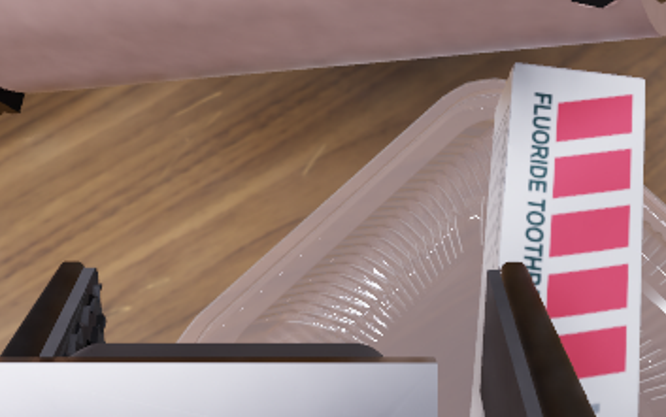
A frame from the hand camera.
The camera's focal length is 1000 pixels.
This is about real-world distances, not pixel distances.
Question: Estimate the distance that separates the spot at (353, 95) and the spot at (257, 34). Use a full sentence.
Answer: A string stretched from the spot at (353, 95) to the spot at (257, 34) would measure 24.8 cm.

Question: What's the camera depth reading for the spot at (51, 302)? Use a full sentence.
Answer: The spot at (51, 302) has a depth from the camera of 15.4 cm.

Question: Give the depth of the spot at (353, 95) relative to the camera. Use a full sentence.
Answer: The camera is separated from the spot at (353, 95) by 36.4 cm.

Question: Of the spot at (257, 34) and the spot at (508, 412), which sits deeper in the scene? Use a full sentence.
Answer: Ranking the spot at (257, 34) and the spot at (508, 412) by depth, the farther comes out as the spot at (508, 412).

